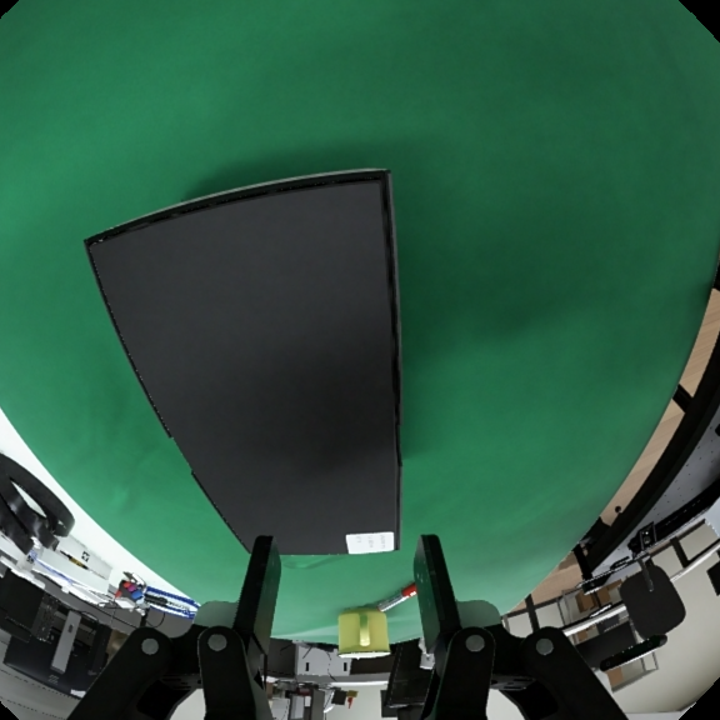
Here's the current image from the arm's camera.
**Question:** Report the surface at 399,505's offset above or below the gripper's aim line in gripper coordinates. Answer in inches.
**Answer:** Down 0.9 in.

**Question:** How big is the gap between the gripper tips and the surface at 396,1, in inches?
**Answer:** Roughly 9.2 in.

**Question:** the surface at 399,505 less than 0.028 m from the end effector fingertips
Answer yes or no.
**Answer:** No.

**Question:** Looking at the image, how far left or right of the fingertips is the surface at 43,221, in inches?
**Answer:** Left 7.7 in.

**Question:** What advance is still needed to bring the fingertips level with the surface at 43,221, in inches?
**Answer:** Roughly 3.3 in.

